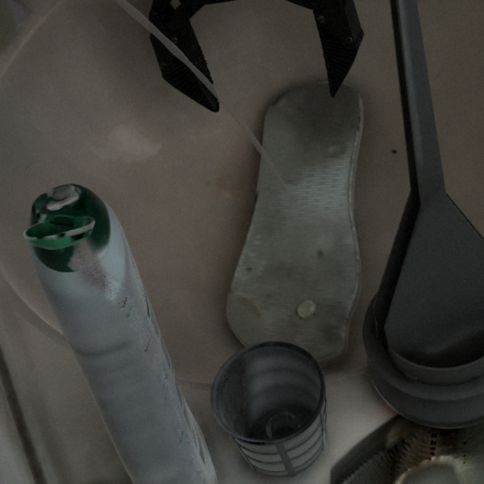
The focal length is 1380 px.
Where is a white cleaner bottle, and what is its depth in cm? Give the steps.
Position in the image: (166, 429)
Opposite edges: (75, 359), (158, 326)
Size in the image = √((158 − 75)² + (359 − 326)²) = 89 px
True size ≈ 4.4 cm
Depth = focal length × true size / size in the image = 1380 × 4.4 / 89 = 68.2 cm
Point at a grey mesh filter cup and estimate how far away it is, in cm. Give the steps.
Position in the image: (277, 421)
Opposite edges: (268, 341), (268, 476)
Size in the image = 476 − 341 = 135 px
True size ≈ 7.8 cm
Depth = focal length × true size / size in the image = 1380 × 7.8 / 135 = 79.7 cm
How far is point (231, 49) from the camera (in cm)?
115.9
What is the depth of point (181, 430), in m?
0.73
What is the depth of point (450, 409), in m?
0.79
